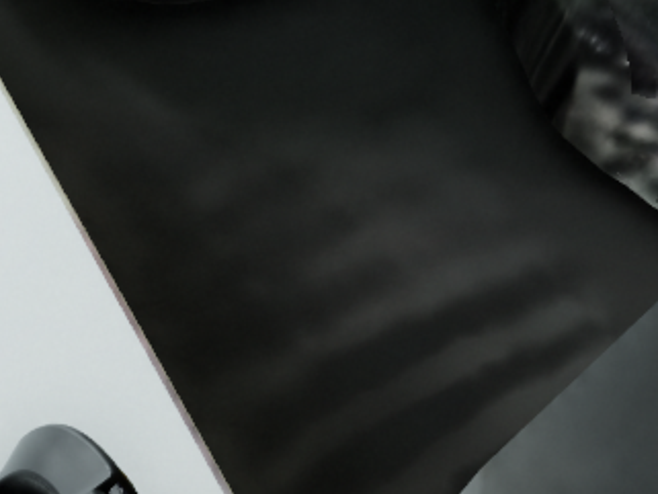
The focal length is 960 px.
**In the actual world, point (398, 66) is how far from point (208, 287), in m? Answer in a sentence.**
The real-world distance between point (398, 66) and point (208, 287) is approximately 0.22 m.

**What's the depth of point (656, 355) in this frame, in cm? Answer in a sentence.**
From the viewpoint of this photo, point (656, 355) is 3 cm away.

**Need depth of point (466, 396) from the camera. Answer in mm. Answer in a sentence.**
Point (466, 396) lies at roughly 405 mm from the camera.

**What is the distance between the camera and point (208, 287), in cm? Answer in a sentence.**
Seen from the camera, point (208, 287) lies at a depth of 45 cm.

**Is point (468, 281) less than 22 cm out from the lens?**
No.

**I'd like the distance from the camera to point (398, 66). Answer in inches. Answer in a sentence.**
Point (398, 66) appears at a camera distance of 23 in.

